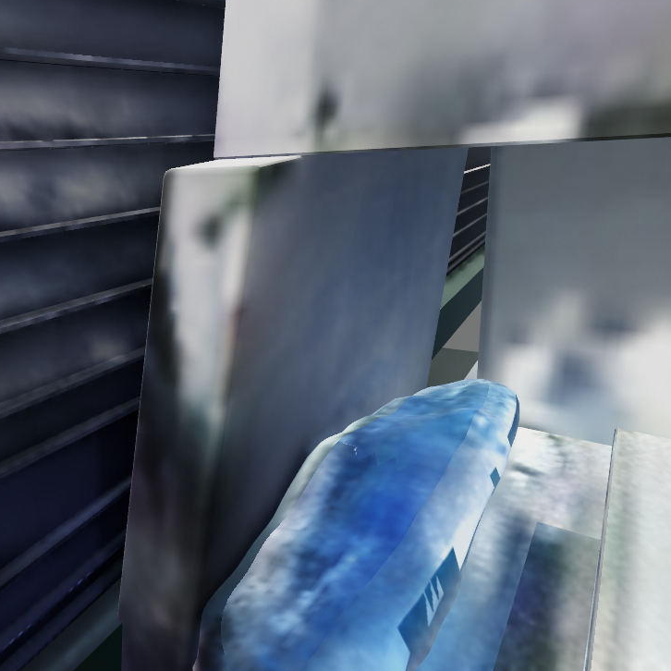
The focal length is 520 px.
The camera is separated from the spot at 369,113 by 11.1 cm.
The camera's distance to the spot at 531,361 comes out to 27.3 cm.
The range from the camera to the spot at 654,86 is 9.0 cm.
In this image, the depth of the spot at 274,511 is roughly 14.6 cm.
